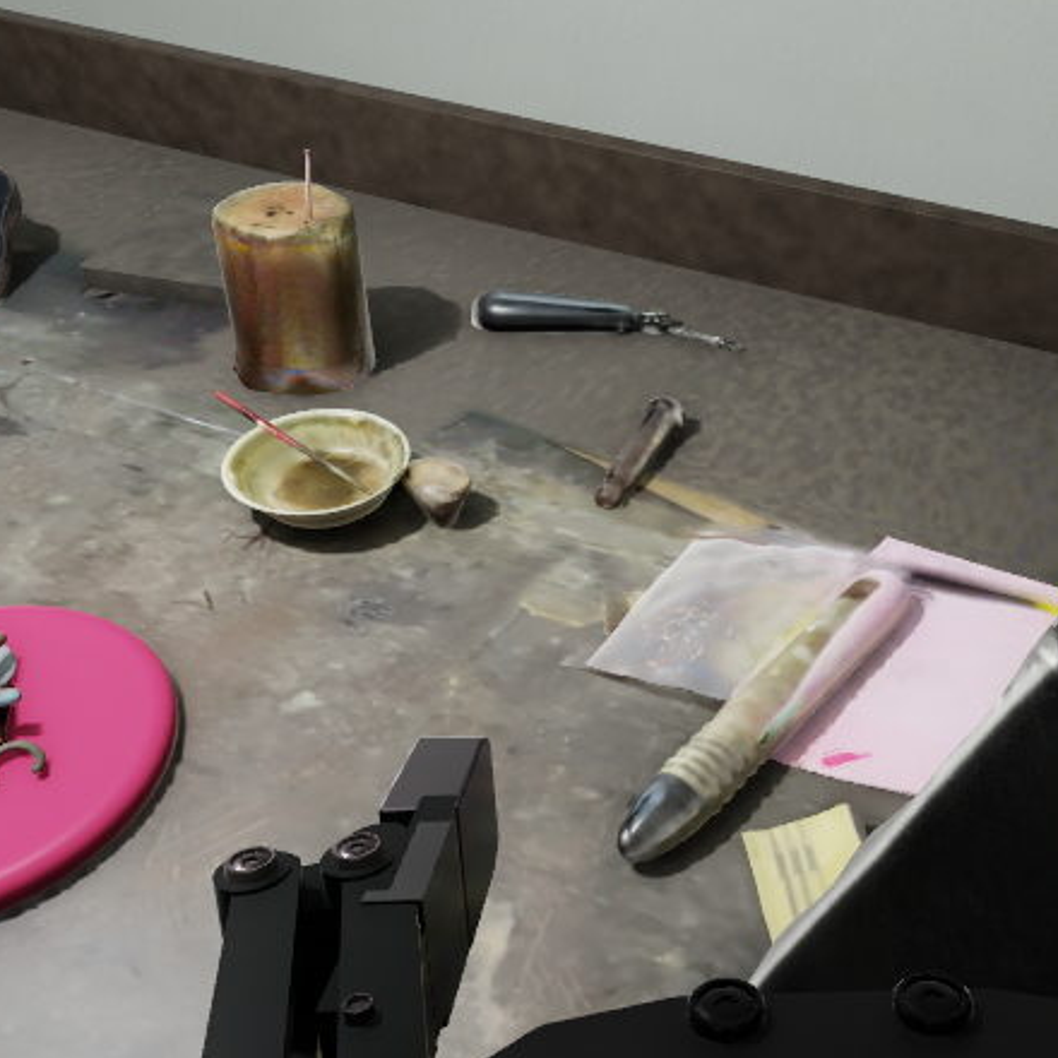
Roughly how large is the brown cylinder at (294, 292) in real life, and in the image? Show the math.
True size: about 9.2 cm
Edge pixels: (278, 182), (309, 394)
Size in pixels = sqrt((309 - 278)^2 + (394 - 182)^2) = 214 px
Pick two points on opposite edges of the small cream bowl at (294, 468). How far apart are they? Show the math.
True size: about 6.9 cm
Edge pixels: (221, 468), (405, 468)
Size in pixels = 405 - 221 = 184 px
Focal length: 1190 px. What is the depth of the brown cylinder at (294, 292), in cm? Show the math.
Depth = focal length * true size / size in pixels = 1190 * 9.2 / 214 = 51.2 cm
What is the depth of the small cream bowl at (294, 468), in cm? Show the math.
Depth = focal length * true size / size in pixels = 1190 * 6.9 / 184 = 44.6 cm
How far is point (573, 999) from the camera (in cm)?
31.4
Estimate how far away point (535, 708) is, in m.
0.394
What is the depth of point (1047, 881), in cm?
25.5
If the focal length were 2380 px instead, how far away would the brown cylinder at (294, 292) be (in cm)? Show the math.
Depth = focal length * true size / size in pixels = 2380 * 9.2 / 214 = 102.3 cm
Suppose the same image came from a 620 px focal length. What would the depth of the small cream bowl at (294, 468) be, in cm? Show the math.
Depth = focal length * true size / size in pixels = 620 * 6.9 / 184 = 23.2 cm
